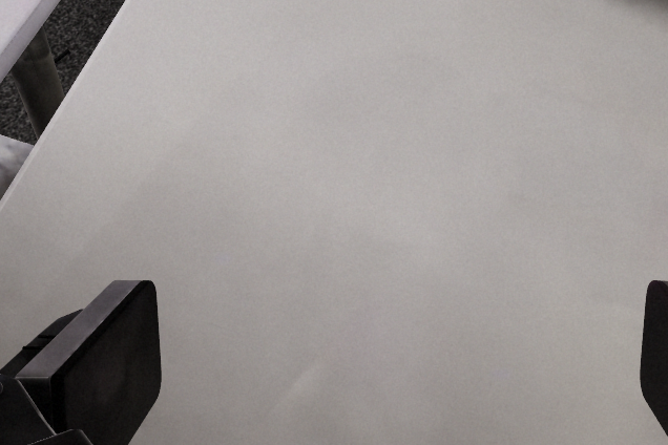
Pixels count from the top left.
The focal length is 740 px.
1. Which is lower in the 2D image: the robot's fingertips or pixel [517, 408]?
pixel [517, 408]
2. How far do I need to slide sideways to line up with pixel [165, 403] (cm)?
left 9.1 cm
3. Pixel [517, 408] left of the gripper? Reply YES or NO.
NO
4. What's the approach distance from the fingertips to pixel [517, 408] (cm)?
about 15.7 cm
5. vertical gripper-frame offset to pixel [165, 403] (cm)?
down 9.3 cm
